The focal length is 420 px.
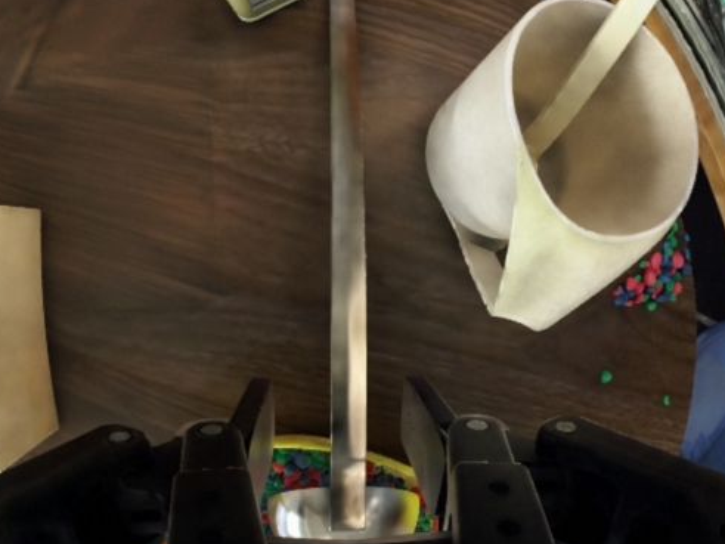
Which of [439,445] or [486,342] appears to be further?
[486,342]

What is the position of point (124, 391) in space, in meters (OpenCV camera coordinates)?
(-0.129, 0.065, 0.199)

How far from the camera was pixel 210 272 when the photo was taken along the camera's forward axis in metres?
0.20

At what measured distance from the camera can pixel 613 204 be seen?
0.15 metres

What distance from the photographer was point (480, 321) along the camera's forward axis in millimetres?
214

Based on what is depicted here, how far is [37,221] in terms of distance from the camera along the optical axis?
0.600 ft

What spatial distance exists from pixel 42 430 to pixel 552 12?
0.999 feet

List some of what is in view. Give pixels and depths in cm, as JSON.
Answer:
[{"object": "silver ladle", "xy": [359, 521], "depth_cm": 13.0}, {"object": "wooden box", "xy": [2, 231], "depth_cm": 15.2}, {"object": "cream utensil", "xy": [579, 93], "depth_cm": 13.1}]

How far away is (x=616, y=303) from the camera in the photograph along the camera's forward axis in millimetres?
219

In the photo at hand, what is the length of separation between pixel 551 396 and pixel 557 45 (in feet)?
0.60

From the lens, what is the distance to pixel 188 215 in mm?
196

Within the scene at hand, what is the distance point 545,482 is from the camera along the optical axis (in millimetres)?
73

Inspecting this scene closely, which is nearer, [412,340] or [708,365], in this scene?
[412,340]

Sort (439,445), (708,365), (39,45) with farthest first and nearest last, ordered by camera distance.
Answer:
(708,365)
(39,45)
(439,445)

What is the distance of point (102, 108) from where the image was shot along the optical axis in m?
0.19

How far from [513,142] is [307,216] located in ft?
0.39

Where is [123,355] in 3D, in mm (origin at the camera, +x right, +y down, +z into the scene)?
(-127, 45, 197)

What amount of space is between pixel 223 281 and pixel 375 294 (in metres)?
0.07
